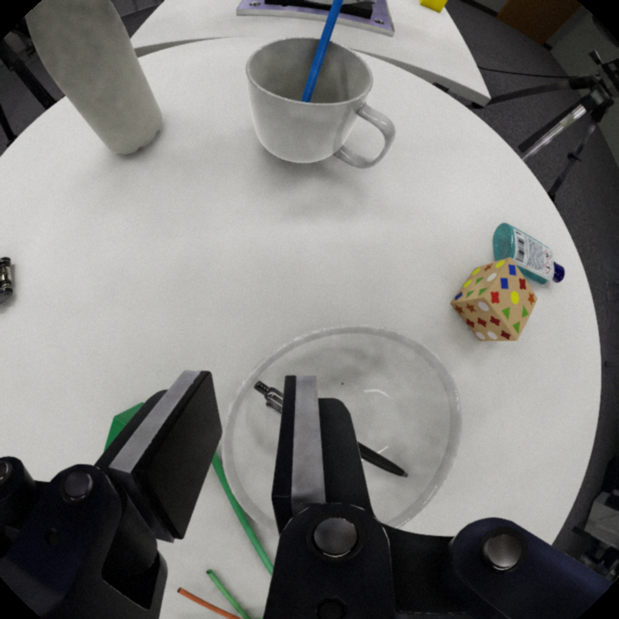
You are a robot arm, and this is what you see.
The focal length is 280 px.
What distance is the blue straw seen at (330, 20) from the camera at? around 5.3 in
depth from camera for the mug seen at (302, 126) around 6.6 in
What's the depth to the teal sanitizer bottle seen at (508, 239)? around 9.2 in
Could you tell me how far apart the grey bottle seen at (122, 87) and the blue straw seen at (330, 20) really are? around 6.9 in
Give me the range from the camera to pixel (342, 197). around 9.6 in
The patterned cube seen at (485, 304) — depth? around 7.9 in
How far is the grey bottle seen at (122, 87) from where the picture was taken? around 5.6 in
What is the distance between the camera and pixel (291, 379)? around 2.5 in
